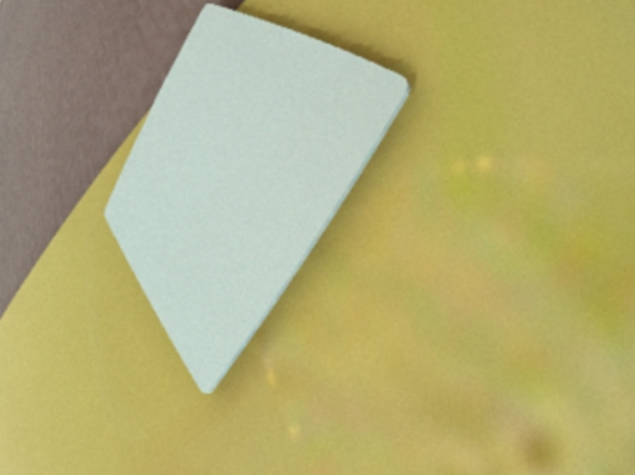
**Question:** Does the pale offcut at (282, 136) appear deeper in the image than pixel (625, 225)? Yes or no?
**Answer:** Yes

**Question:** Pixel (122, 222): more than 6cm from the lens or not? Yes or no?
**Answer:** Yes

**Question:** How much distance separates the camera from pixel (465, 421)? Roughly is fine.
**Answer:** 5cm

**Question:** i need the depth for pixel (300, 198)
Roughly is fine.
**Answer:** 6cm

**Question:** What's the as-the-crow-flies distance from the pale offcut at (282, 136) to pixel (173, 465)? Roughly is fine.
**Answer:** 7cm

